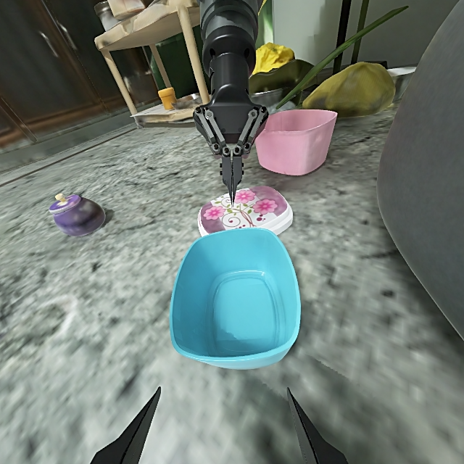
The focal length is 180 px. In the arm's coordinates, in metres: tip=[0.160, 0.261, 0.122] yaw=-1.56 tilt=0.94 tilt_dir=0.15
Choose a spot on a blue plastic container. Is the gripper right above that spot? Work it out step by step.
Blue plastic container: pixel (253, 326)
Going straight down, the gripper lands at: (244, 400)
Offset right in the image: about 0.014 m
Offset up in the image: about 0.061 m
Image right, in the arm's axes = (cos(yaw), sin(yaw)) = (cos(-1.56), sin(-1.56)) = (0.011, -1.000)
Image up, in the arm's axes = (-sin(yaw), cos(yaw)) = (1.000, 0.011)
Move = offset right * image right + offset up * image up = 0.014 * (0.011, -1.000) + 0.061 * (1.000, 0.011) = (0.061, -0.013) m
Target = tip + move = (0.160, 0.261) + (0.061, -0.013) = (0.221, 0.248) m
Distance to move = sqrt(0.061^2 + (-0.013)^2) = 0.062 m
Lined up (within 0.02 m)? 0.062 >= 0.02, so no
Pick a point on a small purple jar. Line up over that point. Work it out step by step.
Small purple jar: pixel (74, 225)
Going straight down, the gripper lands at: (244, 400)
Offset right in the image: about -0.348 m
Offset up in the image: about 0.275 m
Image right, in the arm's axes = (cos(yaw), sin(yaw)) = (cos(-1.56), sin(-1.56)) = (0.011, -1.000)
Image up, in the arm's axes = (-sin(yaw), cos(yaw)) = (1.000, 0.011)
Move = offset right * image right + offset up * image up = -0.348 * (0.011, -1.000) + 0.275 * (1.000, 0.011) = (0.271, 0.351) m
Target = tip + move = (0.160, 0.261) + (0.271, 0.351) = (0.431, 0.612) m
Distance to move = sqrt(0.271^2 + 0.351^2) = 0.443 m
Already lined up (within 0.02 m)? 0.443 >= 0.02, so no
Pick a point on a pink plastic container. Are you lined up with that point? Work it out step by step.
Pink plastic container: pixel (293, 143)
Going straight down, the gripper lands at: (244, 400)
Offset right in the image: about 0.128 m
Offset up in the image: about 0.378 m
Image right, in the arm's axes = (cos(yaw), sin(yaw)) = (cos(-1.56), sin(-1.56)) = (0.011, -1.000)
Image up, in the arm's axes = (-sin(yaw), cos(yaw)) = (1.000, 0.011)
Move = offset right * image right + offset up * image up = 0.128 * (0.011, -1.000) + 0.378 * (1.000, 0.011) = (0.379, -0.124) m
Target = tip + move = (0.160, 0.261) + (0.379, -0.124) = (0.539, 0.137) m
Distance to move = sqrt(0.379^2 + (-0.124)^2) = 0.399 m
Lined up (within 0.02 m)? 0.399 >= 0.02, so no
